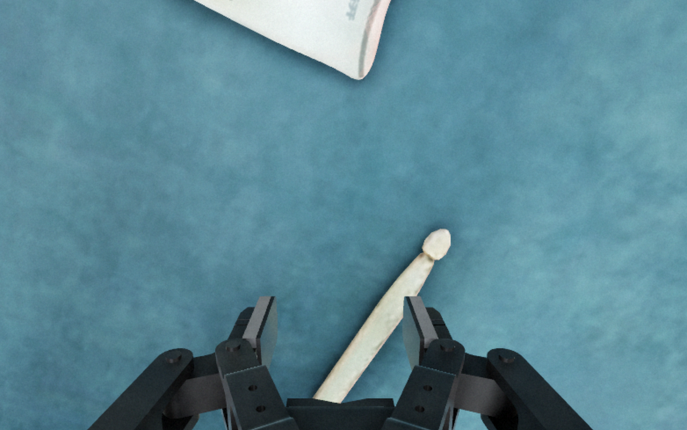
- d(the spot at pixel column 154, row 42, the wooden drumstick near column 355, row 353) (metres): 0.202
- d(the spot at pixel column 321, row 339, the spot at pixel column 461, row 147) (metres): 0.143
- d(the spot at pixel column 526, row 283, the spot at pixel column 646, row 382) (metres): 0.111
- d(the spot at pixel column 639, row 404, the spot at pixel column 326, row 222) (metres): 0.240
- the wooden drumstick near column 355, row 353 observed depth (metres): 0.250
- camera range to the spot at pixel column 321, row 339 (metres): 0.265
